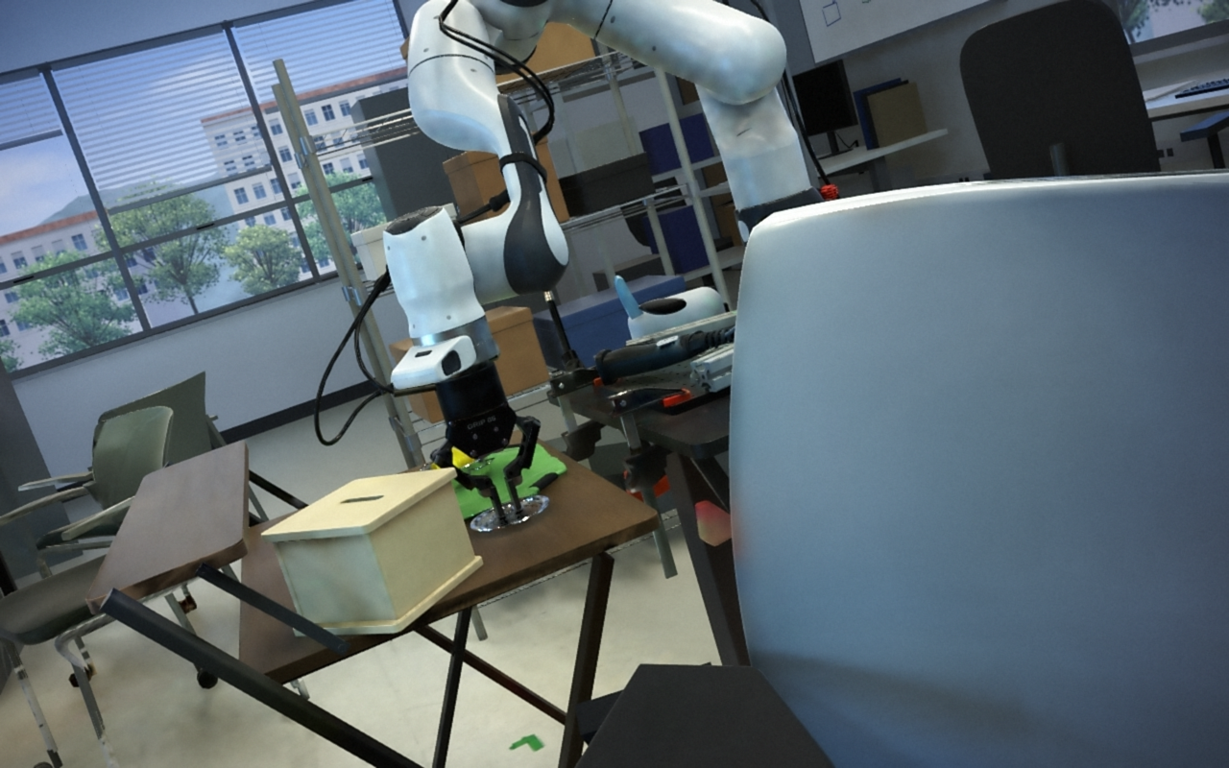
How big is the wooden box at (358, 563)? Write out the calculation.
Real size ≈ 18.9 cm
Edges: (291, 596), (461, 515)
Size in the image = √((461 − 291)² + (596 − 515)²) = 188 px
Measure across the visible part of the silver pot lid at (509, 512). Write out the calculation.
Real size ≈ 9.6 cm
Edges: (470, 526), (549, 500)
Size in the image = √((549 − 470)² + (526 − 500)²) = 83 px
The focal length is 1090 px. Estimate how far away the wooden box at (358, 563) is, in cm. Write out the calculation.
Depth = focal length × real size / size in the image = 1090 × 18.9 / 188 = 109.6 cm
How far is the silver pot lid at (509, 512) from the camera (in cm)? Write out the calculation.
Depth = focal length × real size / size in the image = 1090 × 9.6 / 83 = 126.1 cm
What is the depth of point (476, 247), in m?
1.25
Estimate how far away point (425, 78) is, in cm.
133.7
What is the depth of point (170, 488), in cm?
141.9
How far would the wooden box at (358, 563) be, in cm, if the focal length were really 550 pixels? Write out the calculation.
Depth = focal length × real size / size in the image = 550 × 18.9 / 188 = 55.3 cm
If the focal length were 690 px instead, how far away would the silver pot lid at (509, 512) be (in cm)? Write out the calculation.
Depth = focal length × real size / size in the image = 690 × 9.6 / 83 = 79.8 cm
